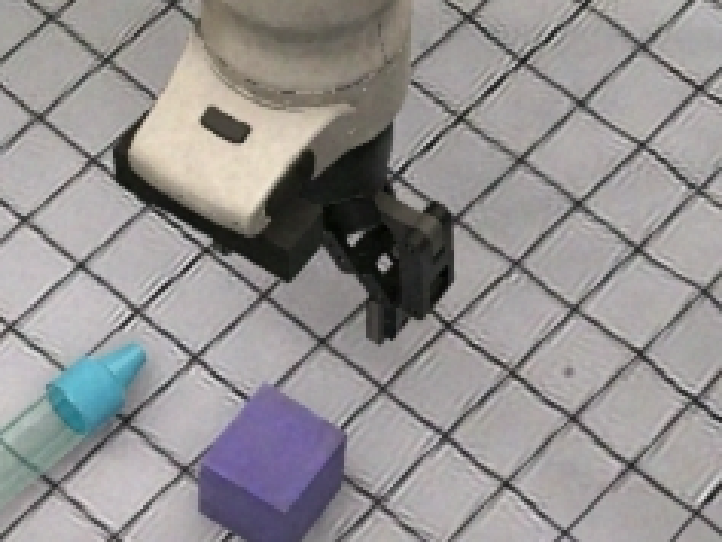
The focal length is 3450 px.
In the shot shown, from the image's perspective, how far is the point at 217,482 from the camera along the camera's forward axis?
5.218 ft

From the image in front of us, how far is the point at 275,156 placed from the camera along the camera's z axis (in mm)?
1402

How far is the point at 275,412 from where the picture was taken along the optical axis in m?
1.600

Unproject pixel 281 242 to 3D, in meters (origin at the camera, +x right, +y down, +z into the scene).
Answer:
(-0.033, -0.012, 1.415)

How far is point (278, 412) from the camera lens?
5.250 ft

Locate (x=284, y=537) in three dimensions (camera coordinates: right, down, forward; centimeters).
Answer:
(-3.5, 12.3, 159.4)

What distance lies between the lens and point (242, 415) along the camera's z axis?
5.246ft

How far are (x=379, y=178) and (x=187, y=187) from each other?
11.6 centimetres

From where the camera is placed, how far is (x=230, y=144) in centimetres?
140.6

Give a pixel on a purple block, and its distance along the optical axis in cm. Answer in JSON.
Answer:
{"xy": [272, 488], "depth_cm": 157.9}

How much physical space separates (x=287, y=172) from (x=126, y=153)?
3.05 inches

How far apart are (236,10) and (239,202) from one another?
0.268 feet

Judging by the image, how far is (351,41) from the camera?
4.536 ft

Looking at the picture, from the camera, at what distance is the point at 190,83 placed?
1.418m

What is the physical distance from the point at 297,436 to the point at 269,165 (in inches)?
8.90
